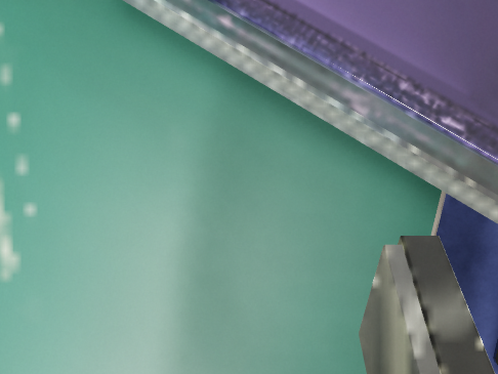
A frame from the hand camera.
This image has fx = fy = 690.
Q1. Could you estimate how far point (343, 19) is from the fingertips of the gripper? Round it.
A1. 12 cm.

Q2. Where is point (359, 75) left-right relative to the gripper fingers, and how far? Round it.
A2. Right 5 cm.

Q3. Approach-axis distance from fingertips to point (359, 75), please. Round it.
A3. 9 cm.

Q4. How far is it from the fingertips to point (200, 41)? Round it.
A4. 14 cm.

